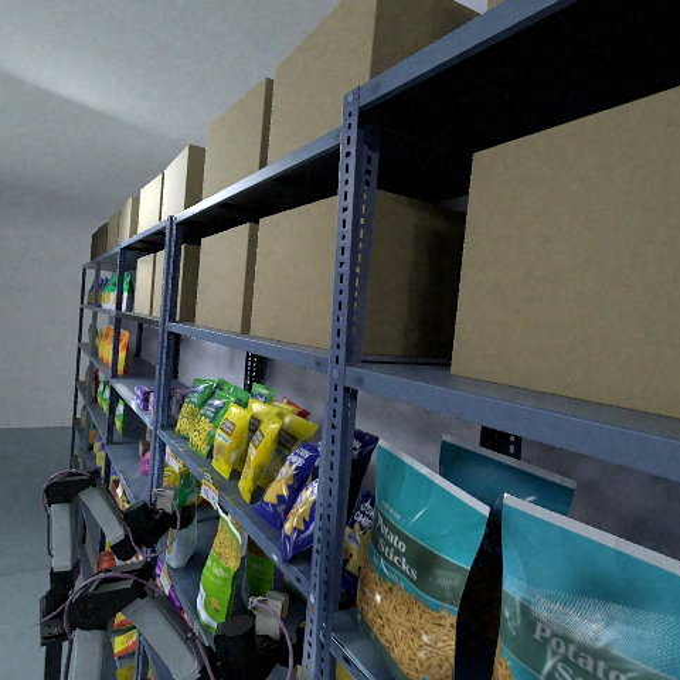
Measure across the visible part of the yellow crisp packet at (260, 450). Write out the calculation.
Actual size ≈ 20.7 cm
Opposite edges: (240, 491), (277, 417)
Size in the image = sqrt((277 - 240)^2 + (491 - 417)^2) = 83 px
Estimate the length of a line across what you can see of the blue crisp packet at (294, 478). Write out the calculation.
Actual size ≈ 19.7 cm
Opposite edges: (264, 520), (319, 444)
Size in the image = sqrt((319 - 264)^2 + (520 - 444)^2) = 94 px
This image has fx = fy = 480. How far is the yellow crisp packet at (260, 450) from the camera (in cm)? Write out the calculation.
Distance = focal length * actual size / size in the image = 480 * 20.7 / 83 = 119.7 cm
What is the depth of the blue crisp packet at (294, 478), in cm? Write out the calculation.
Distance = focal length * actual size / size in the image = 480 * 19.7 / 94 = 100.6 cm
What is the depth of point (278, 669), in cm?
112.4
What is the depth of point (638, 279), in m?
0.455
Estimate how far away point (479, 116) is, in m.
0.704
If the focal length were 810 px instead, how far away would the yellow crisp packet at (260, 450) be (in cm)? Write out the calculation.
Distance = focal length * actual size / size in the image = 810 * 20.7 / 83 = 202.0 cm
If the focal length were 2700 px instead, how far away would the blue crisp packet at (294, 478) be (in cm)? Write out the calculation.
Distance = focal length * actual size / size in the image = 2700 * 19.7 / 94 = 565.9 cm
